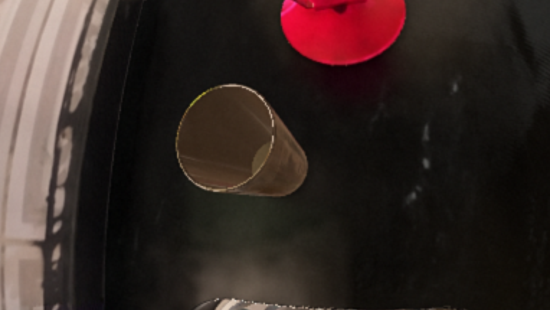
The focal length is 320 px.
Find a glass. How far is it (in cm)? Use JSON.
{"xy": [244, 131], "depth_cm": 25.4}
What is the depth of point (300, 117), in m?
0.29
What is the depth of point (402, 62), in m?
0.27
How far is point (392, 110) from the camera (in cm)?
25.8
